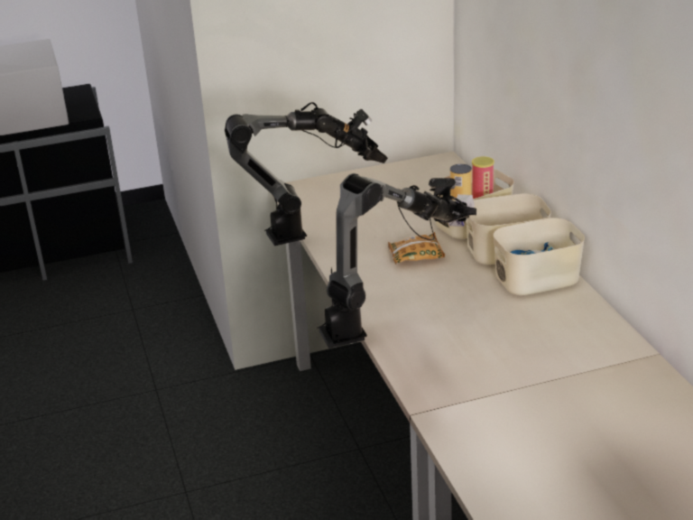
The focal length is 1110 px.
The camera sees the orange snack bag at (x=427, y=251) at a depth of 334 cm.
The camera sees the cream bin at (x=538, y=275) at a depth of 313 cm.
The camera sees the point at (x=642, y=437) at a depth of 260 cm.
The camera sees the point at (x=651, y=445) at a depth of 257 cm.
The camera sees the point at (x=631, y=468) at a depth of 251 cm.
The camera sees the point at (x=297, y=303) at a depth of 404 cm.
